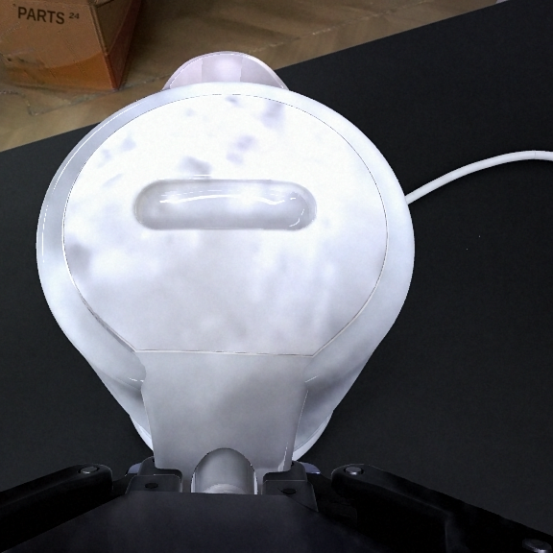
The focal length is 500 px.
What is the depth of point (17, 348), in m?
0.33
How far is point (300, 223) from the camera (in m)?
0.17
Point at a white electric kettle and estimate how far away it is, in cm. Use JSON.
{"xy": [191, 321], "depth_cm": 14.3}
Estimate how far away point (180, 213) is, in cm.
16.9
